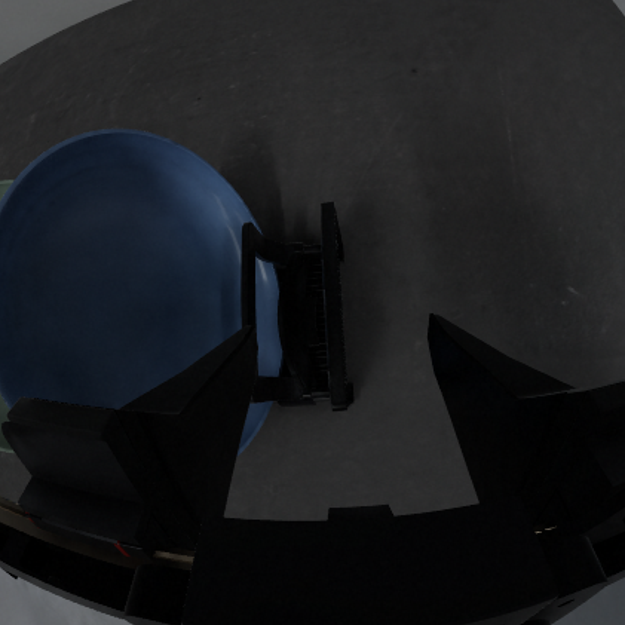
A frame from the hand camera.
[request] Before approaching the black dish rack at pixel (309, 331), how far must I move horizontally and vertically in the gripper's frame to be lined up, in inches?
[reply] To center the black dish rack at pixel (309, 331) on the tool axis, the gripper moves 0.7 inches left and 2.9 inches down.
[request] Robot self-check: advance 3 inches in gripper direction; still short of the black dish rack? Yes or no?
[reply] yes
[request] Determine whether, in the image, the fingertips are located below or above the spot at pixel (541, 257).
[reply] In the image, the fingertips are below the spot at pixel (541, 257).
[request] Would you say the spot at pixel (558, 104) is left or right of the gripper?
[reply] For the spot at pixel (558, 104), it's right.
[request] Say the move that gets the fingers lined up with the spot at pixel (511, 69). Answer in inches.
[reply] Adjust 7.5 inches right and 5.1 inches up.
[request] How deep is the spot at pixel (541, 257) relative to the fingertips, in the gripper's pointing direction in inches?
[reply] 5.7 inches ahead.
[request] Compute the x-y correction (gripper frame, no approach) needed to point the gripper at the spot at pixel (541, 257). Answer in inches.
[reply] To center the spot at pixel (541, 257) on the tool axis, the gripper moves 6.5 inches right and 1.3 inches down.
